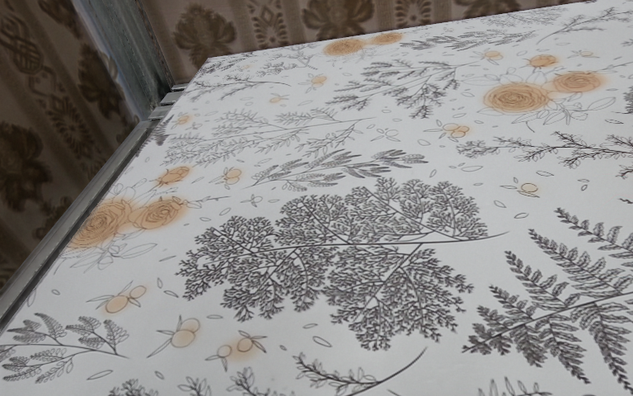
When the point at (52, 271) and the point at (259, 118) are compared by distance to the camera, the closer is the point at (52, 271).
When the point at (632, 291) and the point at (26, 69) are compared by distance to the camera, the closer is the point at (632, 291).
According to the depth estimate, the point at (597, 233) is 0.19 meters from the camera.
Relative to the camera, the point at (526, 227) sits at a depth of 0.21 meters.
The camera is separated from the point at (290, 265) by 0.22 meters.
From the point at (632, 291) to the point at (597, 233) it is 0.03 meters.
